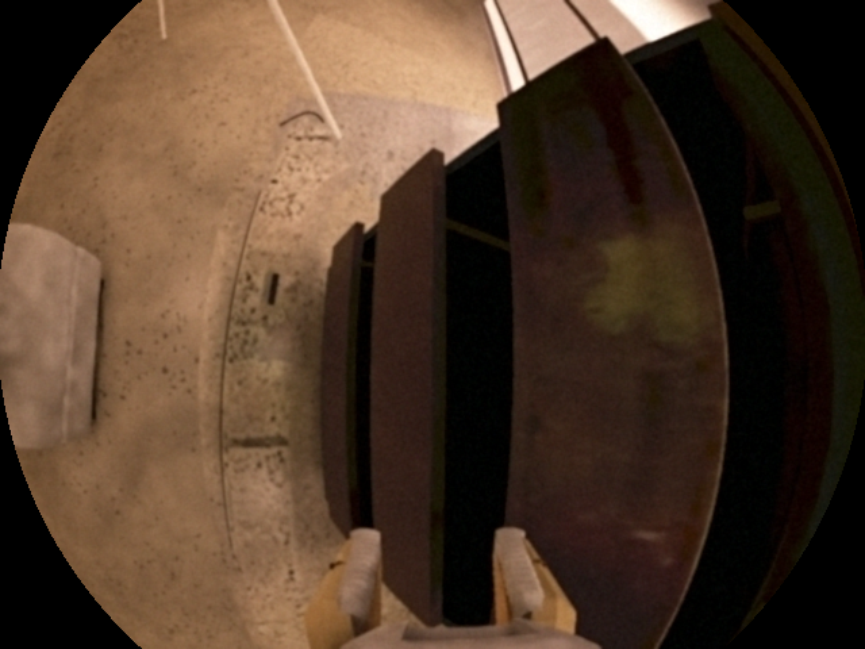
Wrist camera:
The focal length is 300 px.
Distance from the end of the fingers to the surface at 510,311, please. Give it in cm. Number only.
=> 44.0
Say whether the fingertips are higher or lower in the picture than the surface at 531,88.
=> lower
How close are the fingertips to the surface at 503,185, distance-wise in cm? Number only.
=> 36.2
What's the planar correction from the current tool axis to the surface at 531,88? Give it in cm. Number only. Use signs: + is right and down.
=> (8.8, -34.4)
